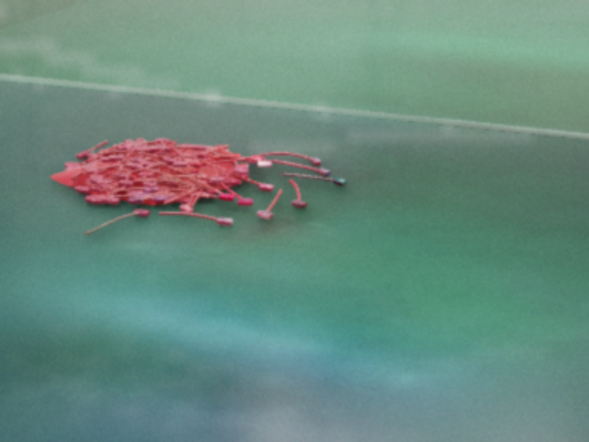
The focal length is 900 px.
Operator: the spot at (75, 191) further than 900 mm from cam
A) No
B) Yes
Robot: A
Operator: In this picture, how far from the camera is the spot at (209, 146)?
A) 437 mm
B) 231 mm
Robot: A
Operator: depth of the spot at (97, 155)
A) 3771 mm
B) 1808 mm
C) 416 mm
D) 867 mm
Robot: C
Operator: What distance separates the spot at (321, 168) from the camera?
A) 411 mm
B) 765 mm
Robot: A
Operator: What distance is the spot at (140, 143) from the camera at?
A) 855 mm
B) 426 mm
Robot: B
